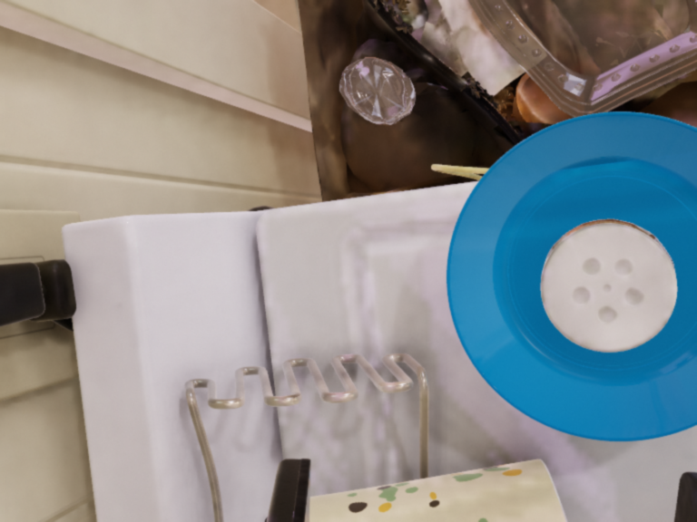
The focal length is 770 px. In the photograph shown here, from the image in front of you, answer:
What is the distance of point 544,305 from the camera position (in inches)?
9.51

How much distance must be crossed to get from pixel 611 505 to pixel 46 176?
302 mm

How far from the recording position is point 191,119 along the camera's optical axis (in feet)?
1.767

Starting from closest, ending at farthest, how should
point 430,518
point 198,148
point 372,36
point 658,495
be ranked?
point 430,518
point 658,495
point 198,148
point 372,36

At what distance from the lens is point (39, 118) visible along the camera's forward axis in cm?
38.2

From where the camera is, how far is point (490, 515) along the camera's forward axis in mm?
281

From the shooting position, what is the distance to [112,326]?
32.8 cm

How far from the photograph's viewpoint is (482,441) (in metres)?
0.343

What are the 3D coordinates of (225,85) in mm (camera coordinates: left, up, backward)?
(87, 125, -551)

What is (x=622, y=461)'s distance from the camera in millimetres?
326

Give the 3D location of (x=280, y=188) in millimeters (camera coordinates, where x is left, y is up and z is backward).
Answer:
(60, 64, -683)

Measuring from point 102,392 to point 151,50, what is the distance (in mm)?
219

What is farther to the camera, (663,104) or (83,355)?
(663,104)

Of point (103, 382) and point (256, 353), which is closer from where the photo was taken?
point (103, 382)

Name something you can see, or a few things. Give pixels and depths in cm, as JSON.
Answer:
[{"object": "potato masher", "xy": [242, 372], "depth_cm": 34.8}]

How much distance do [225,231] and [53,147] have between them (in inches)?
4.00

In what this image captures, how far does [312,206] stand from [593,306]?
162 millimetres

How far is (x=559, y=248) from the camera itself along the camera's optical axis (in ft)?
0.785
